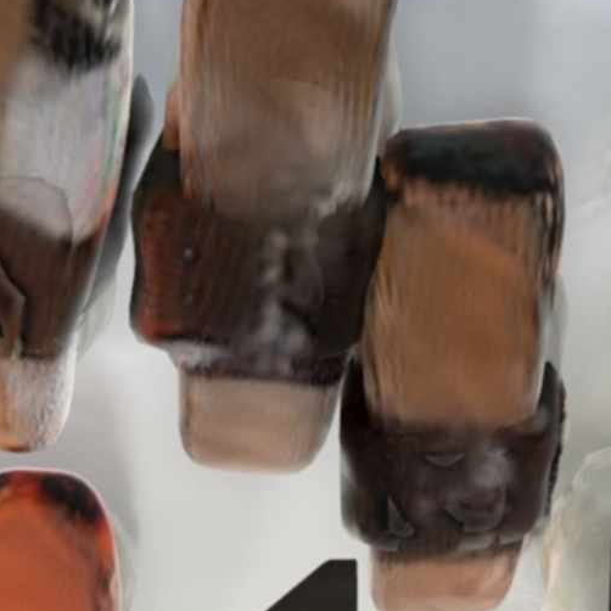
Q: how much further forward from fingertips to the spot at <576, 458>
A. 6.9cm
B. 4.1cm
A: B
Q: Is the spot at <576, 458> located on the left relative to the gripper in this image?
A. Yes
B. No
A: B
